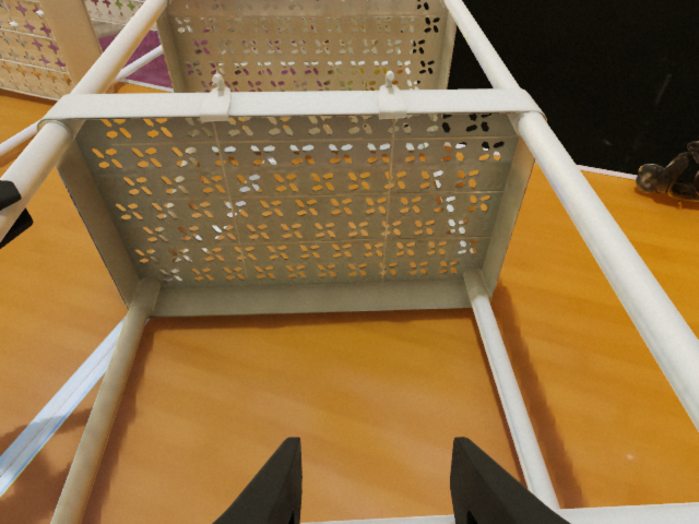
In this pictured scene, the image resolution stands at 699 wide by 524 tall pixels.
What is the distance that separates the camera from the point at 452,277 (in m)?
0.45

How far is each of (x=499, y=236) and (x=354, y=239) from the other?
0.395 feet

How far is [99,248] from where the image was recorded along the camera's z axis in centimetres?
36.1

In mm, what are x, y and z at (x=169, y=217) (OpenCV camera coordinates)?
(-143, -35, 381)

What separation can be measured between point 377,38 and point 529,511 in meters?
0.56

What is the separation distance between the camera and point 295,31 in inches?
21.24

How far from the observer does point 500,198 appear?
15.09 inches

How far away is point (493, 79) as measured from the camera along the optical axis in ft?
1.14

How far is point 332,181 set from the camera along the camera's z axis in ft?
1.20

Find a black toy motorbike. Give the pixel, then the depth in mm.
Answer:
(658, 177), 543 mm

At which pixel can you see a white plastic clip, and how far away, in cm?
(393, 99), 30.0 cm

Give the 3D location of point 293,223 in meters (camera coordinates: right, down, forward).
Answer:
(-0.046, -0.032, 0.391)

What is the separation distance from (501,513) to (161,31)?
1.845 ft

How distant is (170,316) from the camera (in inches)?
16.46

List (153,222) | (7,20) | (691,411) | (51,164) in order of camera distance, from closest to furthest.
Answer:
(691,411) < (51,164) < (153,222) < (7,20)

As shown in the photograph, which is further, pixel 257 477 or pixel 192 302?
pixel 192 302

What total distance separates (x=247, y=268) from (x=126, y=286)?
101 millimetres

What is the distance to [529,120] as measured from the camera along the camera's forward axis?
29.4 centimetres

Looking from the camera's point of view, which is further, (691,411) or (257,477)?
(691,411)
